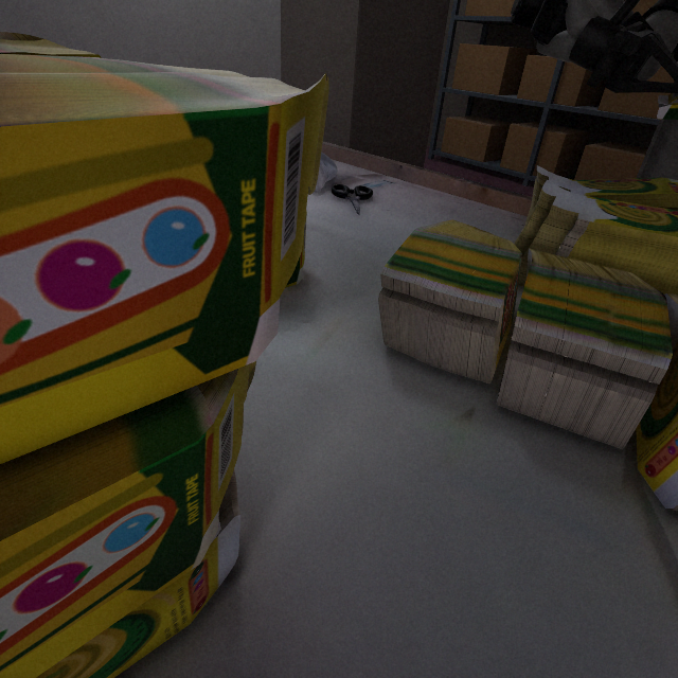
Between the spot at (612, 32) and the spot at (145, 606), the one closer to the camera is the spot at (145, 606).
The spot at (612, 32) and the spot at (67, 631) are 0.79 m apart.
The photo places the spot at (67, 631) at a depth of 0.13 m.
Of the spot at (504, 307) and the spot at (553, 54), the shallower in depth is the spot at (504, 307).
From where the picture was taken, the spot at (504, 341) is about 0.43 m away.
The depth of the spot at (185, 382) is 0.13 m.
